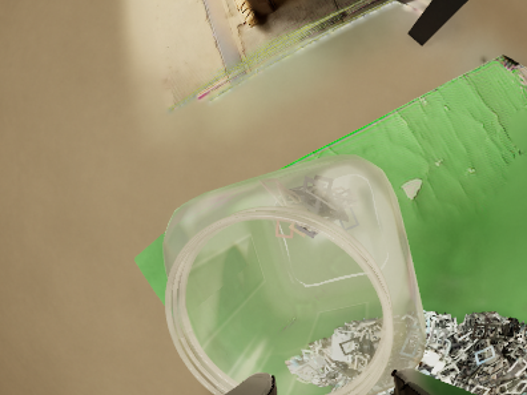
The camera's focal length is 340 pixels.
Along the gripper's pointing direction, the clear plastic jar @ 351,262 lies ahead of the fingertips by 21 centimetres.
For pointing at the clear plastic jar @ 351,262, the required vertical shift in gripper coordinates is down.
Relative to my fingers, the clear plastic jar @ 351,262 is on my right.
